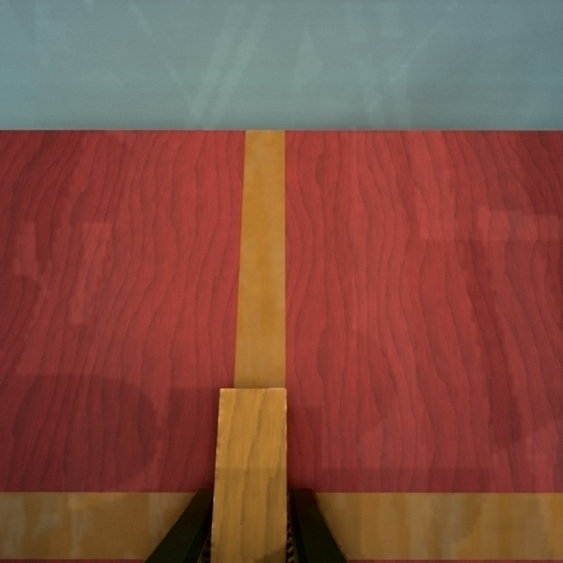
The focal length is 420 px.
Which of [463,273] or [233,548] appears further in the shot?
[463,273]

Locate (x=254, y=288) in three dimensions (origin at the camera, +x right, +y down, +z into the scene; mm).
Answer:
(-8, 2, 126)

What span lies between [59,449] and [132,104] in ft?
0.44

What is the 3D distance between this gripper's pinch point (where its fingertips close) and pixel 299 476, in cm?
1.4

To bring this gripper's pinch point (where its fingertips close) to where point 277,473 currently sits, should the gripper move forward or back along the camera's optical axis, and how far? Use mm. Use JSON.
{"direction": "back", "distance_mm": 17}

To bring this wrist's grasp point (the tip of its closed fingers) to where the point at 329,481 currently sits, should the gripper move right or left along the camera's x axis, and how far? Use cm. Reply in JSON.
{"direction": "right", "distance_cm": 1.8}

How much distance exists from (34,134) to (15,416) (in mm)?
99

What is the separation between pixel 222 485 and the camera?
8.1 cm

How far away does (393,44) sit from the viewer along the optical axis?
0.15 meters

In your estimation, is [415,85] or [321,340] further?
[415,85]

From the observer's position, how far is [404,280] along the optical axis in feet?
0.42

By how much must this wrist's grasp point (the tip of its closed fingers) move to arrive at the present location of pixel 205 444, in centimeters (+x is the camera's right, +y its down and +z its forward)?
(-1.4, -1.5, 0.9)

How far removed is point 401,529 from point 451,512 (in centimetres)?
1.3

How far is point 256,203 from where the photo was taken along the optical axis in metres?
0.14

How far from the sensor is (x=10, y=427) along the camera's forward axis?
11.0cm

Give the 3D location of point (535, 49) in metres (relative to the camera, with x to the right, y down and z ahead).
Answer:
(0.092, -0.083, 0.151)

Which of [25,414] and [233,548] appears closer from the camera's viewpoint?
[233,548]

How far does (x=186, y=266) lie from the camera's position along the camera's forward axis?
0.13m

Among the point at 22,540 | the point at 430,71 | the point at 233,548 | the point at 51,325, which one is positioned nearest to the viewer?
the point at 233,548

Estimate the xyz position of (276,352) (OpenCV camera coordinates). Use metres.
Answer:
(-0.001, 0.020, 0.118)

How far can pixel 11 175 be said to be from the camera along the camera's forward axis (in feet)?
0.47

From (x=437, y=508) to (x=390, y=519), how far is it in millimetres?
12

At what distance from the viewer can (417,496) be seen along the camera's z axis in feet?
0.34

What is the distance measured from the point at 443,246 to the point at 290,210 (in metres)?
0.05

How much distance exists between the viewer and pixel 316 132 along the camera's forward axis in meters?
0.15

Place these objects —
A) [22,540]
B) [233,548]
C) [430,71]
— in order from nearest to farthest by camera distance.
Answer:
[233,548] < [22,540] < [430,71]

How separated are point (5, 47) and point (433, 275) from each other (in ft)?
0.56
